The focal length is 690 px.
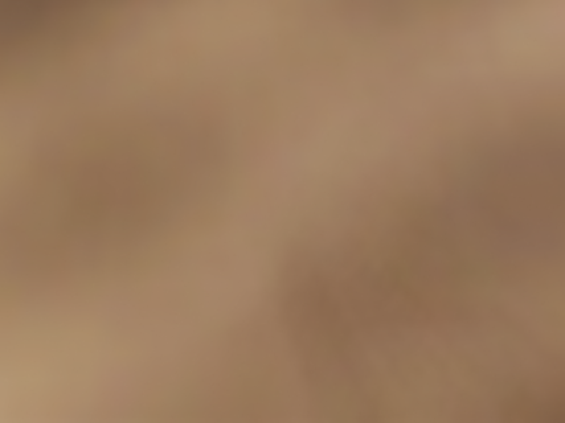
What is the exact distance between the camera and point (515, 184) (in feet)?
0.605

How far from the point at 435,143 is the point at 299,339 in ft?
0.213

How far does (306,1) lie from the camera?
20.5 centimetres

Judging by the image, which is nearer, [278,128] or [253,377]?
[253,377]

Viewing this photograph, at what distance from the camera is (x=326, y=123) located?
0.632ft

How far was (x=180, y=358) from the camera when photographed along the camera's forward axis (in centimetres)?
17.4

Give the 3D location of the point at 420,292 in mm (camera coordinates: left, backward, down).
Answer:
(-35, -177, 21)

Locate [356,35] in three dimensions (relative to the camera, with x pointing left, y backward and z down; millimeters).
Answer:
(-21, -201, -51)

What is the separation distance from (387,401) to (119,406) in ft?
0.216

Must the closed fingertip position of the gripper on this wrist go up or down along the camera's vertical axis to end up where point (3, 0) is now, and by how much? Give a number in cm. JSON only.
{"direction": "up", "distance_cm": 5.0}

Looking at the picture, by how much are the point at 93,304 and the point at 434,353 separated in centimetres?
8.8

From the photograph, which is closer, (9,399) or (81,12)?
(9,399)

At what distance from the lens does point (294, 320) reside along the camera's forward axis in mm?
176

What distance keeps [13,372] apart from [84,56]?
3.61 inches

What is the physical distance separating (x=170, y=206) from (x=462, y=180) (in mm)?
79

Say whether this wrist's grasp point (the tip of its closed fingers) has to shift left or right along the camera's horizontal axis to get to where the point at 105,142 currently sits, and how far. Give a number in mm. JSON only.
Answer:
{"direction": "left", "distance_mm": 52}

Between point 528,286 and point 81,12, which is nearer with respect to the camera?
point 528,286

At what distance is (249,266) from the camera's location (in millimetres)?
181

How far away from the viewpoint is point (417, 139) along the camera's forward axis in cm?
19.0

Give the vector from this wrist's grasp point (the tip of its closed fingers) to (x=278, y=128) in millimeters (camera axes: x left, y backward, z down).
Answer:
(3, -97, -8)

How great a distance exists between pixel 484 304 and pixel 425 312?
0.015 meters

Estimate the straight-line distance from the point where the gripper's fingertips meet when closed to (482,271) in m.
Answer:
0.099

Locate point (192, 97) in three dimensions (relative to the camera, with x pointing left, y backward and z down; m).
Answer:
(0.026, -0.197, -0.033)

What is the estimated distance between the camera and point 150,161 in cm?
19.2

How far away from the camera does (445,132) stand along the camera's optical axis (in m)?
0.190
